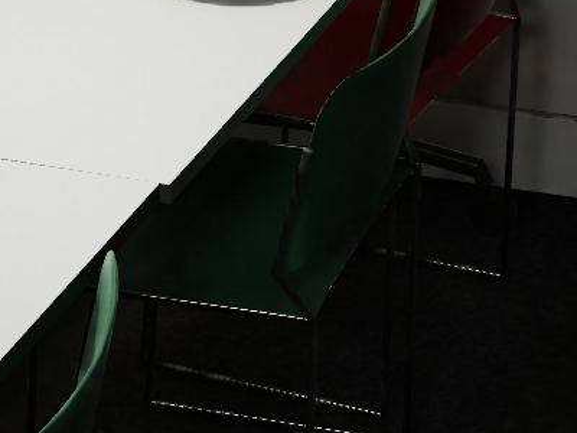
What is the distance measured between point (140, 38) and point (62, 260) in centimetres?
58.4

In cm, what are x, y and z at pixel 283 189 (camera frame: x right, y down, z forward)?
(-0.7, -3.5, 393.0)

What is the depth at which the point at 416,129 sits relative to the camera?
4.907 m

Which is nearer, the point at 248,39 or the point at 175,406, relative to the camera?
the point at 248,39

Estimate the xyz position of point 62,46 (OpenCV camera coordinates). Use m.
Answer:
(-0.277, -0.208, 3.640)

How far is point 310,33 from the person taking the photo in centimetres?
368.0

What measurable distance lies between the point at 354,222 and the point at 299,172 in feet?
0.710

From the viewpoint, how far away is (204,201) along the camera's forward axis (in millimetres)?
3915

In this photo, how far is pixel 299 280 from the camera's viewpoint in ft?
12.163

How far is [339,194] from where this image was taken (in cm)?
358.3

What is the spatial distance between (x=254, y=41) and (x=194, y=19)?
104 millimetres

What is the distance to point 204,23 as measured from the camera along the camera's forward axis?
3695 millimetres

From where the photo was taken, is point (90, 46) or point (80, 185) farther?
point (90, 46)

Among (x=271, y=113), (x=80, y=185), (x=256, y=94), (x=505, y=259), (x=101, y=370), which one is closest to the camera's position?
(x=101, y=370)

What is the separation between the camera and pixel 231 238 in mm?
3821

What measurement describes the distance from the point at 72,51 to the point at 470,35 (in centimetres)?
91.2

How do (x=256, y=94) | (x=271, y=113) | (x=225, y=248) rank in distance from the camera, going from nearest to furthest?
(x=256, y=94) → (x=225, y=248) → (x=271, y=113)

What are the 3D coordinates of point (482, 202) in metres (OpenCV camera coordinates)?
(0.310, -0.022, 4.719)

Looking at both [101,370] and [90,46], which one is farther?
[90,46]

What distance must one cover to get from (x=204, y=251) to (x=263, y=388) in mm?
577

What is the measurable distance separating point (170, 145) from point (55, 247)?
0.900 feet

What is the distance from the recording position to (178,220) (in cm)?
387.2

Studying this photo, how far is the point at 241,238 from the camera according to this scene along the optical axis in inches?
150.42
